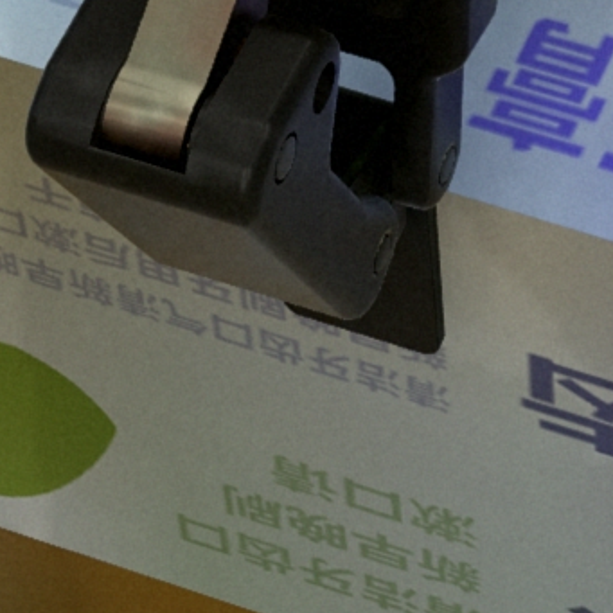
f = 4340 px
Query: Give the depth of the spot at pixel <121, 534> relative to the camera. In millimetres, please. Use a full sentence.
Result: In this image, the depth of the spot at pixel <121, 534> is roughly 630 mm.
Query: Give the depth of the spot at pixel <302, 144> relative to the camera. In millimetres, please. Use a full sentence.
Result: In this image, the depth of the spot at pixel <302, 144> is roughly 458 mm.
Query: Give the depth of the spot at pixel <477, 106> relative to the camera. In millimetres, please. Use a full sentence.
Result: In this image, the depth of the spot at pixel <477, 106> is roughly 531 mm.
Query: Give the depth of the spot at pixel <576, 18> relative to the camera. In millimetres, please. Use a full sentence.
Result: In this image, the depth of the spot at pixel <576, 18> is roughly 538 mm.
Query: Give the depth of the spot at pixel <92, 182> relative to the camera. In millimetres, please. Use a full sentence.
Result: In this image, the depth of the spot at pixel <92, 182> is roughly 458 mm.
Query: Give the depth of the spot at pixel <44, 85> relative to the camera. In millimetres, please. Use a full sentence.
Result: In this image, the depth of the spot at pixel <44, 85> is roughly 455 mm.
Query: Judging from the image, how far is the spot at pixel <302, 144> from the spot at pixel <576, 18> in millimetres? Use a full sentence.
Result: As the crow flies, the spot at pixel <302, 144> to the spot at pixel <576, 18> is 89 mm.
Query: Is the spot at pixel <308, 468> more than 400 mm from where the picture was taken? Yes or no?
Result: yes
